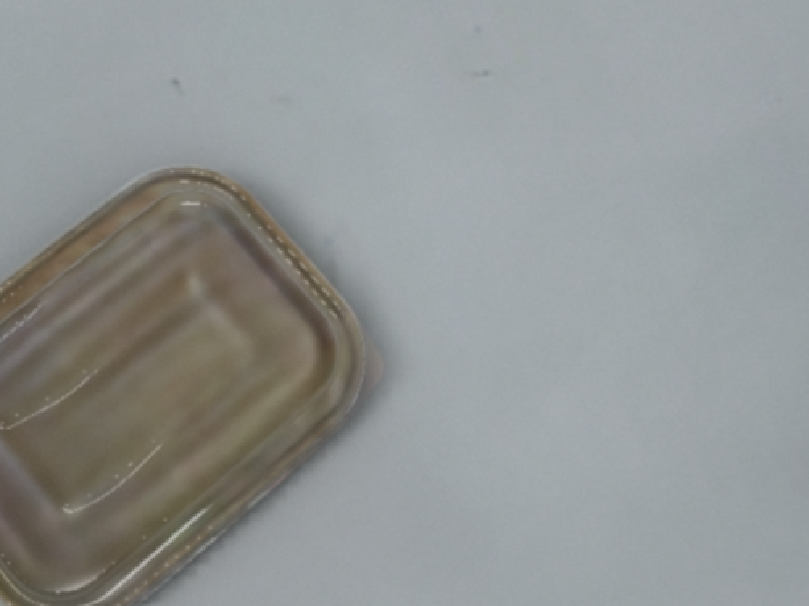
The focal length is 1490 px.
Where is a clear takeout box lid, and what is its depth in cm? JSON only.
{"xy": [4, 442], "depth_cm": 53.5}
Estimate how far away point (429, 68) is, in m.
0.639
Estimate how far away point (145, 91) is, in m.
0.623
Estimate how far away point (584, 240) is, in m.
0.624
